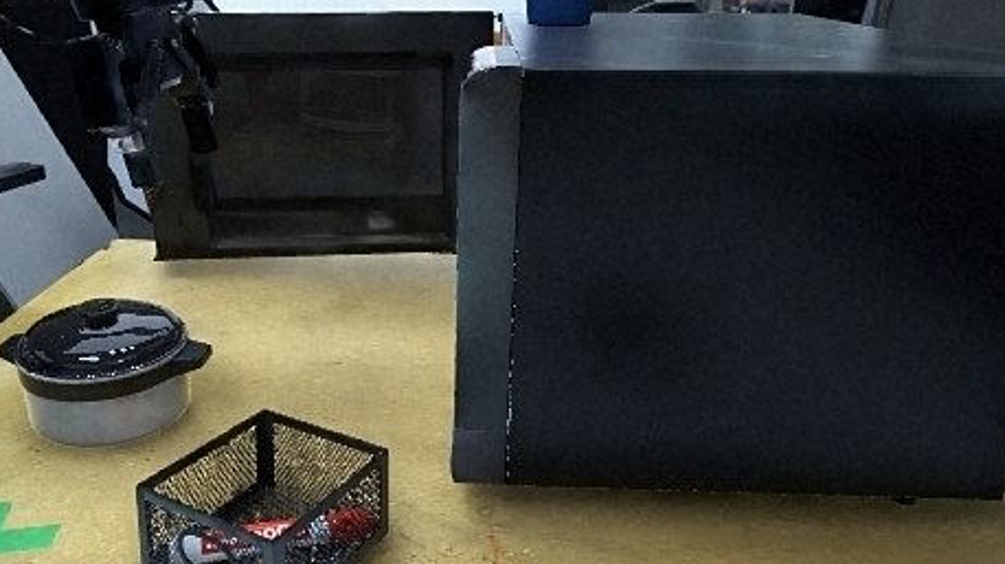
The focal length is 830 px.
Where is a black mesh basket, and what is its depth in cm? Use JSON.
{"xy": [266, 459], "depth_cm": 56.2}
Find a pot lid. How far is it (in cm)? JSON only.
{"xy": [71, 350], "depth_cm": 59.4}
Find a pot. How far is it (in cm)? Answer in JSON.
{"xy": [165, 387], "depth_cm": 62.2}
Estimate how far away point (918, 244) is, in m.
0.463
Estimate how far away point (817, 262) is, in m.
0.470
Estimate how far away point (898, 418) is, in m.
0.503
